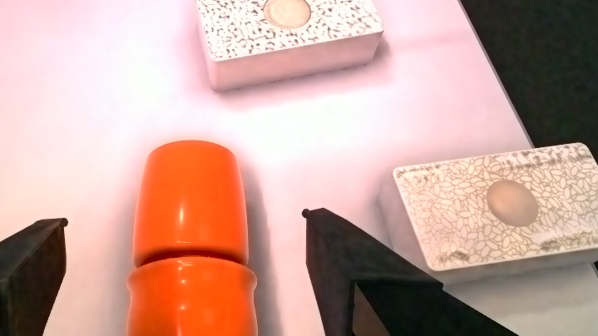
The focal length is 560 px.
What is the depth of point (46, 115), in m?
0.228
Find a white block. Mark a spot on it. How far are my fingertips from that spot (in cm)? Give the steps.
Where the fingertips would meet: pixel (185, 227), depth ≈ 11.9 cm
White block: pixel (454, 213), depth ≈ 18.3 cm
Ahead = object depth - fingertip depth = 18.3 - 11.9 = 6.4 cm
Right of the fingertips ≈ 8.4 cm
Down from the fingertips ≈ 0.8 cm
Straight-line distance = √(ahead² + right² + down²) = √(6.4² + 8.4² + 0.8²) = 10.6 cm
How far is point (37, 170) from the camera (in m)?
0.216
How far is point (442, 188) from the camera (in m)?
0.188
